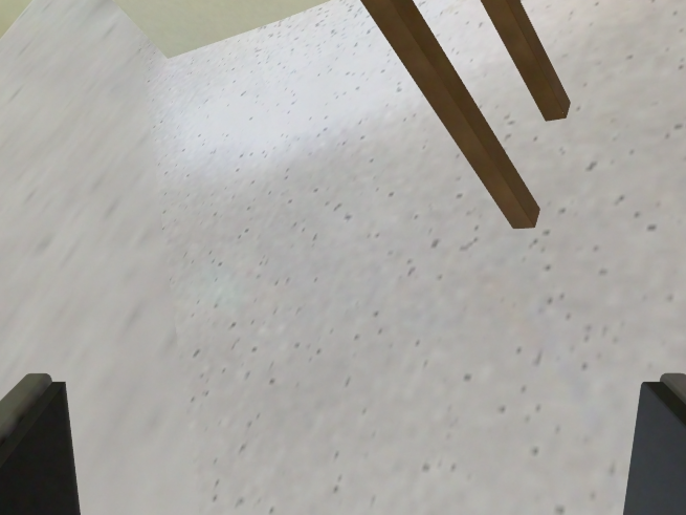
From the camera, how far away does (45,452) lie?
100 millimetres

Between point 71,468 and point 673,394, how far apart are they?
0.303ft

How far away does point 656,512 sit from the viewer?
0.346 feet

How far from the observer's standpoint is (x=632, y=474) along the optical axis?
0.11 meters

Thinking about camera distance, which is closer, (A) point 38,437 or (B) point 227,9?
(A) point 38,437

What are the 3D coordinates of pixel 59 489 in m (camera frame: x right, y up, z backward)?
(-0.043, -0.035, -0.105)

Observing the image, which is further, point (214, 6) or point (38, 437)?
point (214, 6)

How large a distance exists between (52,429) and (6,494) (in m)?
0.02

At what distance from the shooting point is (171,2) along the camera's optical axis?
2.447ft

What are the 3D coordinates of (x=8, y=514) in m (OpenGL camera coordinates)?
(-0.042, -0.032, -0.088)

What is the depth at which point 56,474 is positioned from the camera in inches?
4.09

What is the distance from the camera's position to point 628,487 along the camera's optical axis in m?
0.12

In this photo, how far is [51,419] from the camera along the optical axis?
4.02 inches

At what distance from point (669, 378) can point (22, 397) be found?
0.315ft

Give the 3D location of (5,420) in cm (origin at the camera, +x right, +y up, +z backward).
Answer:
(-4.6, -2.2, -9.4)

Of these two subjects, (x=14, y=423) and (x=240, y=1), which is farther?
(x=240, y=1)

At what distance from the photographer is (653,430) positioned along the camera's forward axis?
10.6cm

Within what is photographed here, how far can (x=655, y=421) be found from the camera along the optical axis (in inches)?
4.16
